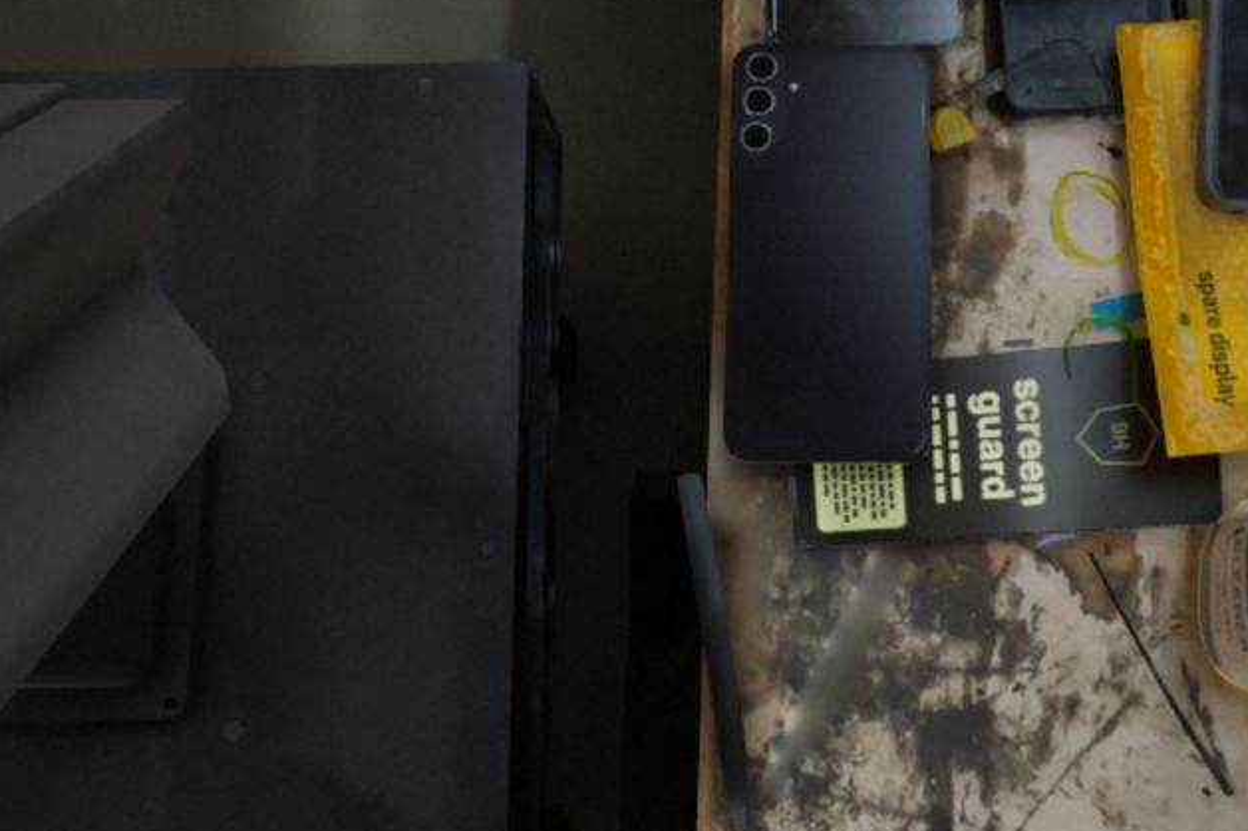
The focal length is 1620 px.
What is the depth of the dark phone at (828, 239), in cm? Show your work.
Actual size ~ 15.7 cm
Edge pixels: (828, 44), (828, 461)
Size in the image = 461 - 44 = 417 px
Distance = focal length * actual size / size in the image = 1620 * 15.7 / 417 = 61.0 cm
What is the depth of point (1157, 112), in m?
0.583
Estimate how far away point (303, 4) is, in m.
1.411
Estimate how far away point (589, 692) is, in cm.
125.6
